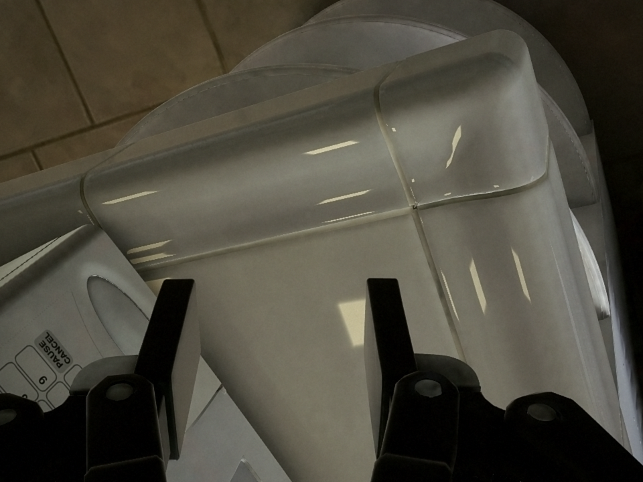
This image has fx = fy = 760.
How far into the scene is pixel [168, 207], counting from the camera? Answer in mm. Pixel [168, 207] sits about 357 mm away.
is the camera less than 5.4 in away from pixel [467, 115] no
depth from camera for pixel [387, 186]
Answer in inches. 12.8 in from the camera.
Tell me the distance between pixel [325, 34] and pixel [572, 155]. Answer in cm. Looks like 31.8 cm.
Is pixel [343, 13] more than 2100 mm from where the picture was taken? no
